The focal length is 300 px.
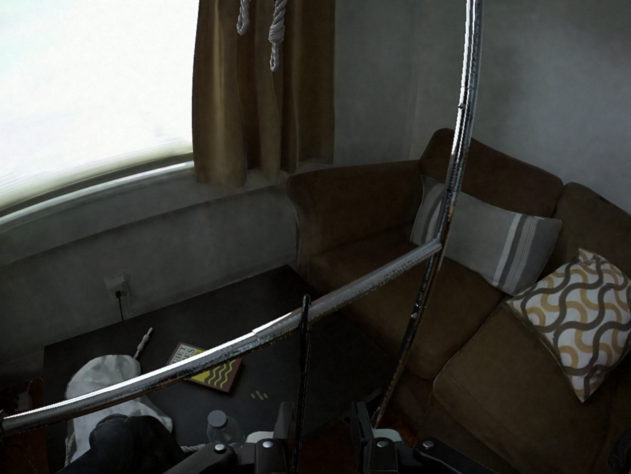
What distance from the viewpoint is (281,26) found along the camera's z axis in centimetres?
24.5

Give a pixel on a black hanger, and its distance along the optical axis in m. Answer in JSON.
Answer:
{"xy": [304, 338], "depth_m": 0.279}

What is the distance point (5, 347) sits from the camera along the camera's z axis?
0.756m

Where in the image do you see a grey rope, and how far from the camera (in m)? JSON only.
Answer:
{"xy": [278, 36], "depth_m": 0.250}

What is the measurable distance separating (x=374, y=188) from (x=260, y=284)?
0.599 metres

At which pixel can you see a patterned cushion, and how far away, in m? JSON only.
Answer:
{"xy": [583, 321], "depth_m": 0.571}

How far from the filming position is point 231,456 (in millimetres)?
90

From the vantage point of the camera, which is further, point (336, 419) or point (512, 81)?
point (512, 81)

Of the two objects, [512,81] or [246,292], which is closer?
[246,292]

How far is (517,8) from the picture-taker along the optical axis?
3.245ft

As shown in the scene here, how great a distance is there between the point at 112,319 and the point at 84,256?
13.60 inches

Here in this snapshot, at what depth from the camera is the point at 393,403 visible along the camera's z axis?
1.010 m

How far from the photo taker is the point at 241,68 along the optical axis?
927 millimetres

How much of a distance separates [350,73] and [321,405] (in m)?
1.434

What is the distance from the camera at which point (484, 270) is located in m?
1.010

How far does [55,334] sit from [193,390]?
0.940m

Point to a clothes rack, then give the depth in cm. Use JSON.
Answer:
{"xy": [421, 252], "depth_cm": 39.1}

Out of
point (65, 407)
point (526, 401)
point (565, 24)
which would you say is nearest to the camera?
point (65, 407)

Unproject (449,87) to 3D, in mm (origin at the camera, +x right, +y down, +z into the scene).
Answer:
(811, -900, 1528)

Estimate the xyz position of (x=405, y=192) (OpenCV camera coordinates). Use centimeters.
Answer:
(40.9, -20.1, 131.0)

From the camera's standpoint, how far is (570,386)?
1.762 feet
